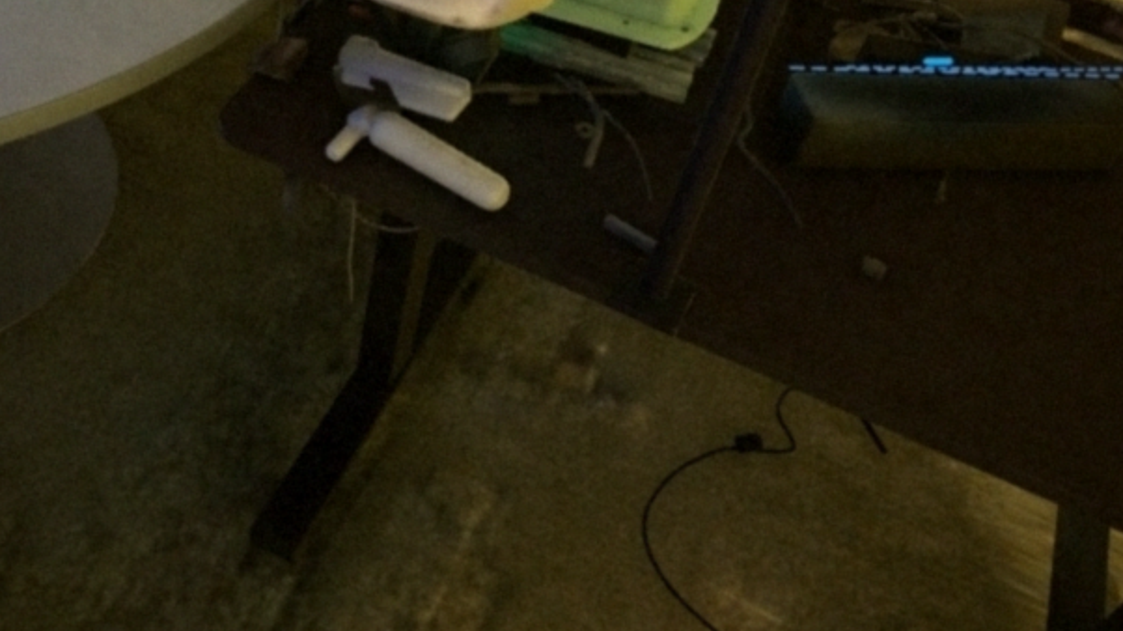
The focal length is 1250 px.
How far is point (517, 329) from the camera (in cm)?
191.4
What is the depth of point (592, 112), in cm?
115.9
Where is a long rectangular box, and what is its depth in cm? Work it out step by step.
Position in the image: (1062, 133)
Opposite edges: (954, 169), (955, 76)
Size in the image = √((955 - 954)² + (169 - 76)²) = 93 px
True size ≈ 8.7 cm
Distance from the camera = focal length · true size / size in the image = 1250 · 8.7 / 93 = 116.9 cm
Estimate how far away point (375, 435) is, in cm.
174.4
